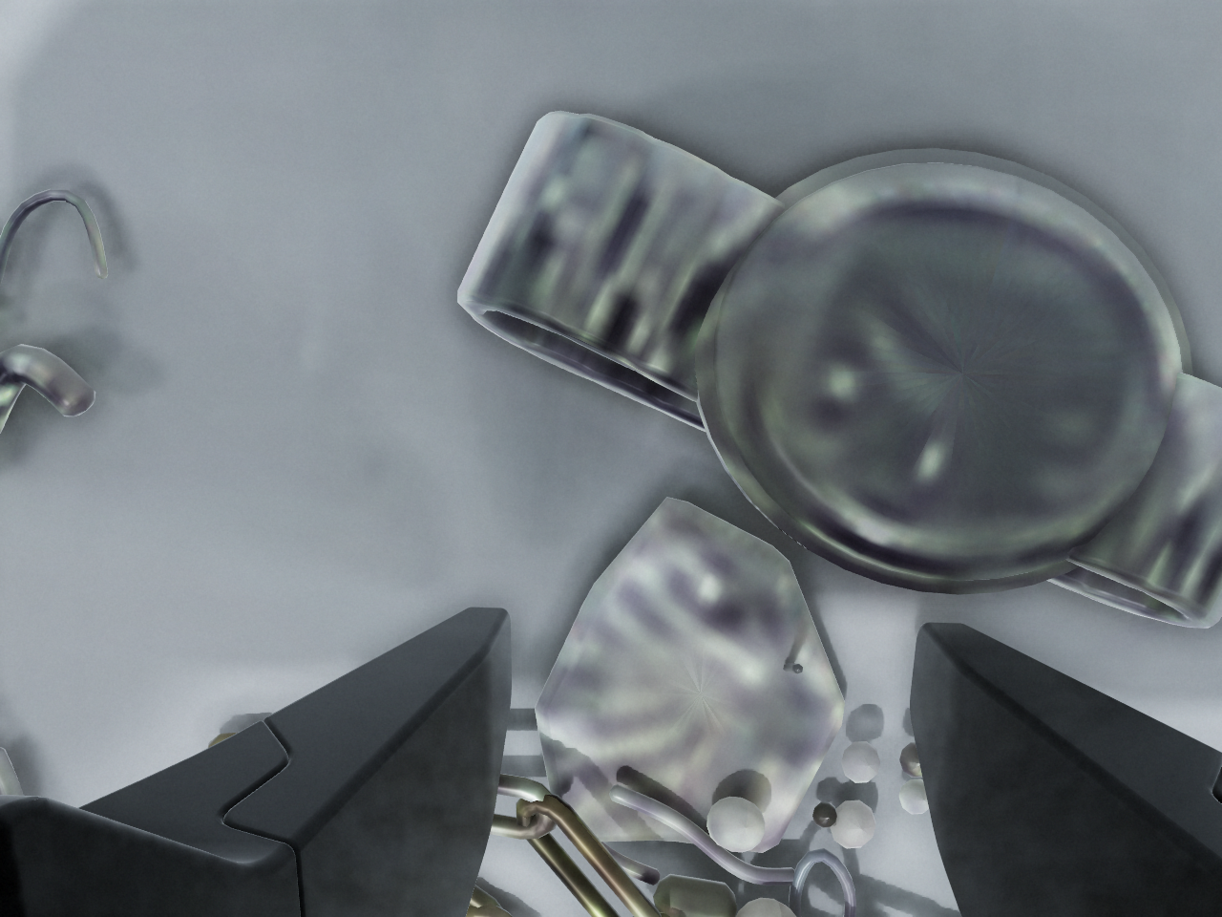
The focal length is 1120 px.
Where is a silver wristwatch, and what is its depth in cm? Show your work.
Location: (841, 348)
Opposite edges: (825, 558), (879, 152)
Apparent size = √((879 − 825)² + (558 − 152)²) = 410 px
Real size ≈ 3.7 cm
Depth = focal length × real size / apparent size = 1120 × 3.7 / 410 = 10.1 cm
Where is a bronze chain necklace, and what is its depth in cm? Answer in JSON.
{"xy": [532, 803], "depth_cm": 11.4}
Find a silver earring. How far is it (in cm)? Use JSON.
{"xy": [60, 386], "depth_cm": 11.3}
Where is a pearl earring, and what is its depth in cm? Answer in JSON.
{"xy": [726, 823], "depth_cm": 11.4}
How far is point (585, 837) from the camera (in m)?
0.113
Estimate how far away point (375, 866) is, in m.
0.072
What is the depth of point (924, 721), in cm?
10.5
